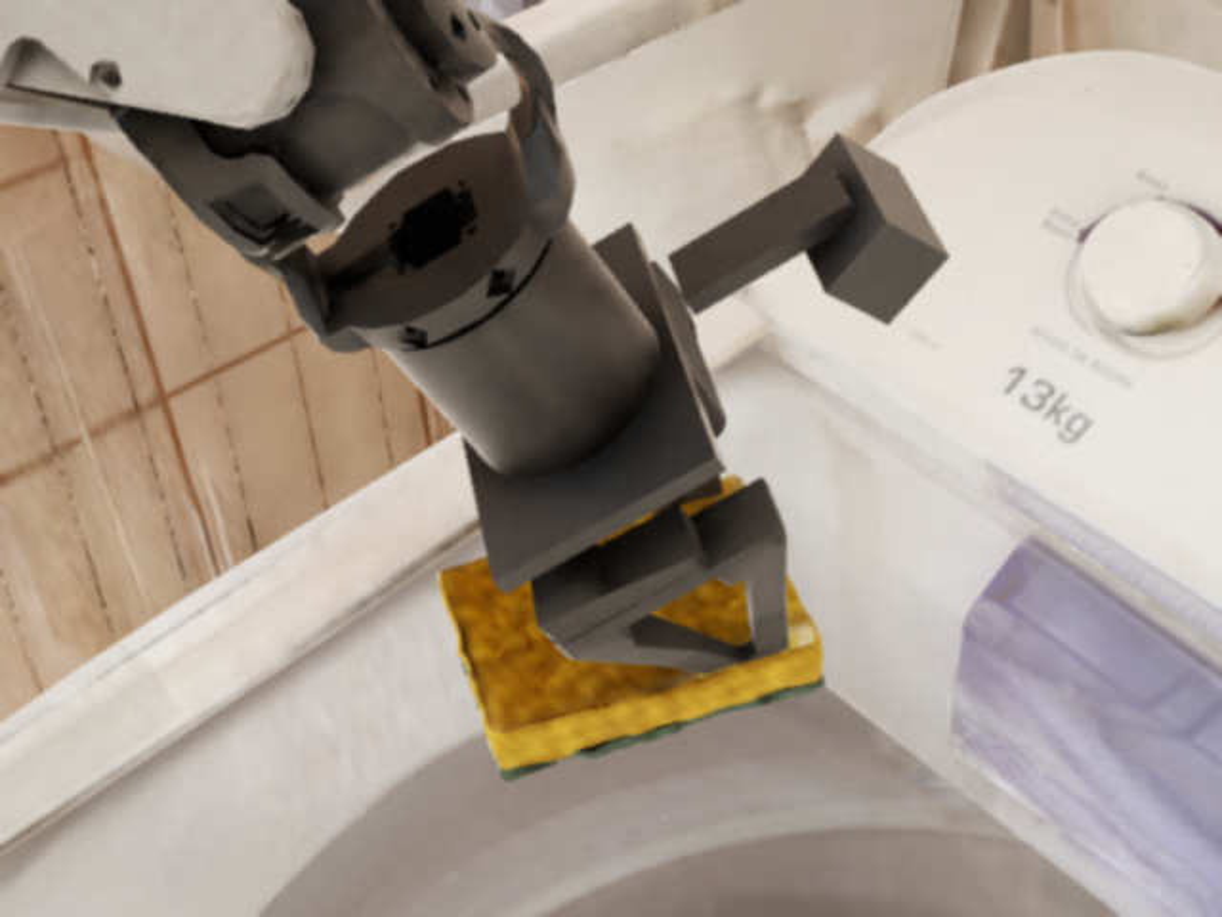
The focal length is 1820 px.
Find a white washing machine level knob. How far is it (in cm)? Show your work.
Location: (1140, 270)
Edge pixels: (1149, 201), (1149, 335)
Span in the image = 335 - 201 = 134 px
Real span ≈ 4.6 cm
Depth = focal length × real span / span in the image = 1820 × 4.6 / 134 = 62.5 cm
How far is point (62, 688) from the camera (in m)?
0.609
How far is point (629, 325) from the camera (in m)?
0.463
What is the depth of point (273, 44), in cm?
36.2
